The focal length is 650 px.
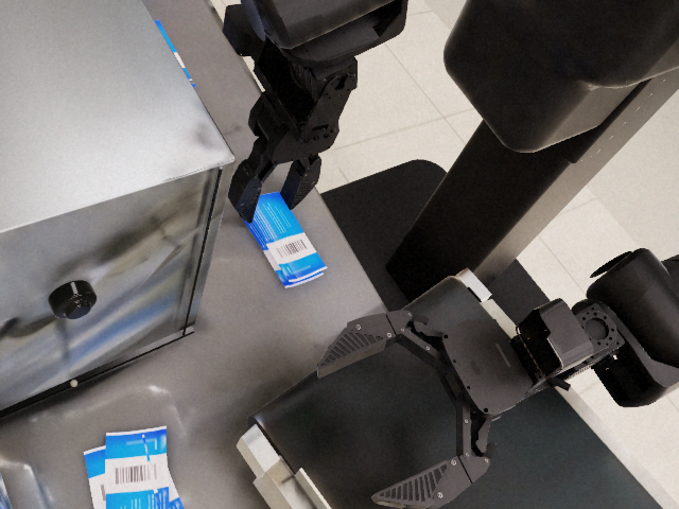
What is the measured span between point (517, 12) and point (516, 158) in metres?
0.344

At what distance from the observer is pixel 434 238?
1171mm

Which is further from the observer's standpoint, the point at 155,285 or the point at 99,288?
the point at 155,285

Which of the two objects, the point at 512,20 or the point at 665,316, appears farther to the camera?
the point at 512,20

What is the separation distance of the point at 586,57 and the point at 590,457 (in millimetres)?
405

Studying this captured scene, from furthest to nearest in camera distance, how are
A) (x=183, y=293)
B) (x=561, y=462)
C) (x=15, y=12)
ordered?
(x=561, y=462), (x=183, y=293), (x=15, y=12)

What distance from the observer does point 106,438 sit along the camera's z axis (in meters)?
0.622

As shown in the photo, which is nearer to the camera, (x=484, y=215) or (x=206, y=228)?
(x=206, y=228)

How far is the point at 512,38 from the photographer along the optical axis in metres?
0.666

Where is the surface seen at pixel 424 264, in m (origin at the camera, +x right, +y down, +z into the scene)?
(0.161, 0.019, 1.220)

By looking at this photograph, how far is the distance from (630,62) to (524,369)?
281 millimetres

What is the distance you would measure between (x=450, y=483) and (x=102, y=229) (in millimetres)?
329

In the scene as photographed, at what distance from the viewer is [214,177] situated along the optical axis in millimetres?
490

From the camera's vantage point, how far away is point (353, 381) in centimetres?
64.9

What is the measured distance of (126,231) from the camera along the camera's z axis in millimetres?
482

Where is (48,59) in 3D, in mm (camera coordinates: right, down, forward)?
(-220, -147, 487)

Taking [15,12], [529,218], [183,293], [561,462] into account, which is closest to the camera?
[15,12]

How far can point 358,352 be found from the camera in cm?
55.6

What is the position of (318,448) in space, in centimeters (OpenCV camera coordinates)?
(-1.9, 18.0, 60.2)

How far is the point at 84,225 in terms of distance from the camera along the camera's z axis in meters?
0.446

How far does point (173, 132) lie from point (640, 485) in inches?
23.09

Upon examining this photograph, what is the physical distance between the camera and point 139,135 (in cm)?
47.4

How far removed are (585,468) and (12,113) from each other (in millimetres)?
621
